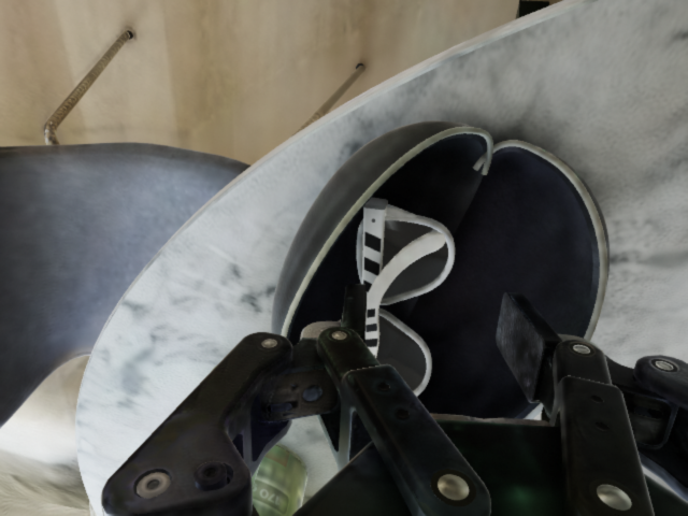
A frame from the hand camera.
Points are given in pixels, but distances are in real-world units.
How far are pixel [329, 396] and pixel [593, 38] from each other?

about 14.9 cm

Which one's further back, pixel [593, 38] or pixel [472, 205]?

pixel [472, 205]

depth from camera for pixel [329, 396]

about 12.2 cm

